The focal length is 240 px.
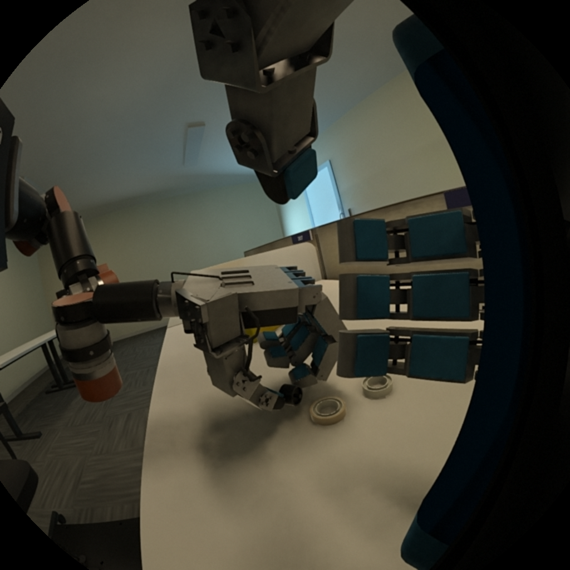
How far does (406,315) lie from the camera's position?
11.9 cm

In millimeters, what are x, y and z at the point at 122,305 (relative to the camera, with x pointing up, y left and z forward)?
(-21, 171, 209)

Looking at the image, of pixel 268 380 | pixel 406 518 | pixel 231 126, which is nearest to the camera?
pixel 231 126

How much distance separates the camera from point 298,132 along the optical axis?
82 mm

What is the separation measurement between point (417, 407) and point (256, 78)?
0.287 meters

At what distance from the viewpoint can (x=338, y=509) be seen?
0.394 ft

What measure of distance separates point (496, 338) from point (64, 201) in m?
0.782

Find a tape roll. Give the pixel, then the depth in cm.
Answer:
(330,402), 25.3 cm

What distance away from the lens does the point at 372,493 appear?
0.412ft

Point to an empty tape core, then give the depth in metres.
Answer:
(367, 381), 0.269 metres

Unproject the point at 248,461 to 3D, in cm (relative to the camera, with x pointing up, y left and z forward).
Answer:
(-17.7, 3.6, 19.1)

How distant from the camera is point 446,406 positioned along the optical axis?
0.188m

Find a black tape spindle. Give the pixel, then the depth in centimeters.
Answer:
[296,397], 25.1 centimeters

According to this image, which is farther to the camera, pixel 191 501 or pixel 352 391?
pixel 352 391

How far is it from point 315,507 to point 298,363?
0.184m

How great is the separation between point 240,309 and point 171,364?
39.7 cm

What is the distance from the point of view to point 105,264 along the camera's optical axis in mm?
453

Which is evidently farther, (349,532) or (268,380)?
(268,380)

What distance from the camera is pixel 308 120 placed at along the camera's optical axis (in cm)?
8.1

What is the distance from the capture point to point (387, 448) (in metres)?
0.167
